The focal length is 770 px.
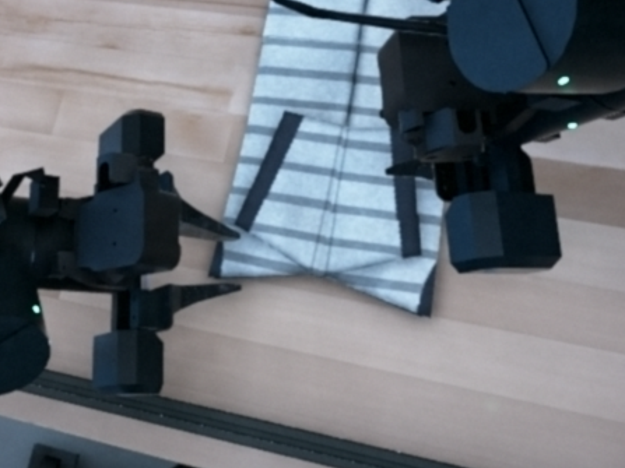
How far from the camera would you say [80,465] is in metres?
1.30

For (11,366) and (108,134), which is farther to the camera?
(108,134)

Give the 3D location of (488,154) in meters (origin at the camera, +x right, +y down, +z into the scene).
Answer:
(0.093, -0.042, 0.419)

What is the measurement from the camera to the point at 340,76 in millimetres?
608

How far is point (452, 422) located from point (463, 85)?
10.57 inches

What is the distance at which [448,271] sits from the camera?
1.874ft

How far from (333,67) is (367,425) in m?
0.27

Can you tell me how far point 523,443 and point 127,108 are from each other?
1.298 ft

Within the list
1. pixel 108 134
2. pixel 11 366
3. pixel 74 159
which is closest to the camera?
pixel 11 366

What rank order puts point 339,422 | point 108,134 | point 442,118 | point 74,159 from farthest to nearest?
point 74,159
point 339,422
point 108,134
point 442,118

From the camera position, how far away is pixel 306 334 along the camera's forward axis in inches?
22.39

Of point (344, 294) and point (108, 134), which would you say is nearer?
point (108, 134)

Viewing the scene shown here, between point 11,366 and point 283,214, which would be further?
point 283,214

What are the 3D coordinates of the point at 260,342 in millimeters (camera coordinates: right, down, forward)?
(-39, 81, 570)

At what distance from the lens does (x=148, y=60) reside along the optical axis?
63.9 cm

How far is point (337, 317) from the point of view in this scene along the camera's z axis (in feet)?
1.87

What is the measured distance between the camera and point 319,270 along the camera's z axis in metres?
0.57

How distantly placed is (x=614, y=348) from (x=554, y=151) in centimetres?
14.7

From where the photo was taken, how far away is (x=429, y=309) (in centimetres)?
55.8

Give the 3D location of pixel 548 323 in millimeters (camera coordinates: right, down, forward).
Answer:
(163, 62, 556)

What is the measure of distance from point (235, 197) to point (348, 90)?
0.401 ft

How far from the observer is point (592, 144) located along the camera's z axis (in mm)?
586

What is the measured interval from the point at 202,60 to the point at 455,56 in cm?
36.2
